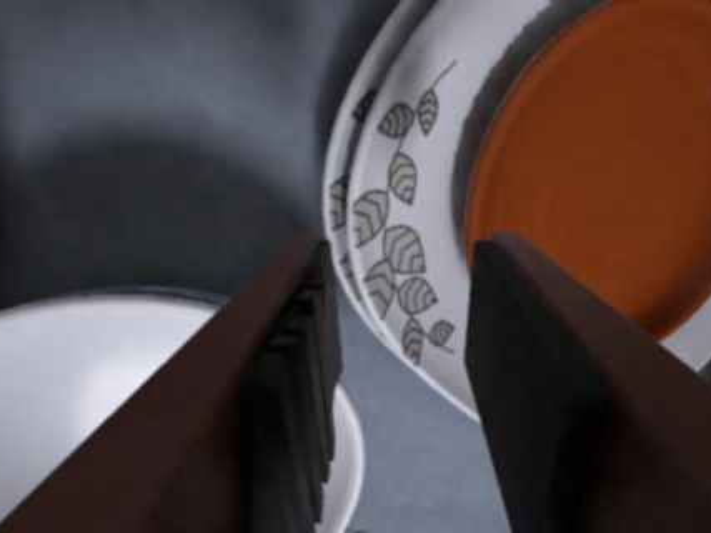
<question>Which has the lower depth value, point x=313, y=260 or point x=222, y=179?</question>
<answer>Point x=313, y=260.</answer>
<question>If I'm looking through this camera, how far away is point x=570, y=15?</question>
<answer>The camera is 12.0 cm from point x=570, y=15.</answer>
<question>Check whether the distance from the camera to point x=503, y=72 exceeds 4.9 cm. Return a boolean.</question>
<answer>true</answer>
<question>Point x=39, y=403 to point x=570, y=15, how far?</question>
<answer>Best guess: 21.7 cm.</answer>
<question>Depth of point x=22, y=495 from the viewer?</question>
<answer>11.6 cm.</answer>
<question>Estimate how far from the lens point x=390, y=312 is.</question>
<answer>Maybe 12.0 cm.</answer>
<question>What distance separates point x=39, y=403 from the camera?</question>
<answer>That's 11.7 cm.</answer>
